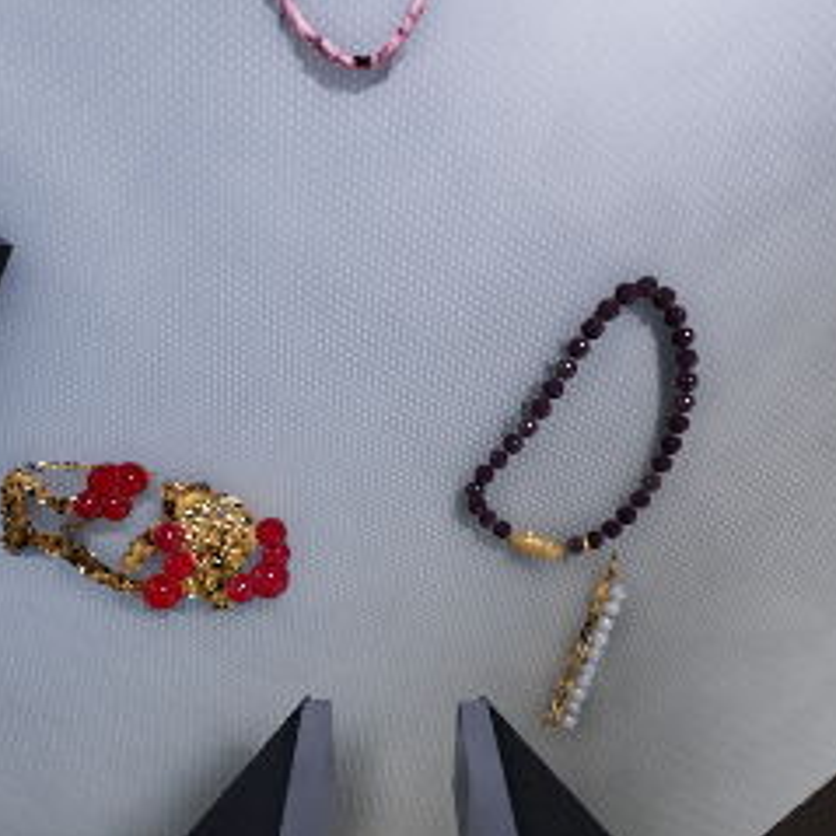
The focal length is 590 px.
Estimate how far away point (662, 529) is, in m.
0.17
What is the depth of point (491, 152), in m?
0.14
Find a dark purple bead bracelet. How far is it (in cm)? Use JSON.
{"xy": [564, 365], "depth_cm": 14.4}
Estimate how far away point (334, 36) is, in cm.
12.8
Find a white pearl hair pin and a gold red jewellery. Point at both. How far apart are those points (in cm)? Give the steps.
White pearl hair pin: at (606, 596), depth ≈ 17.6 cm
Gold red jewellery: at (222, 578), depth ≈ 17.2 cm
Gap across the image ≈ 11.4 cm
Depth gap = 17.6 - 17.2 = 0.4 cm
Distance = √(gap across the image² + depth gap²) = √(11.4² + 0.4²) = 11.4 cm
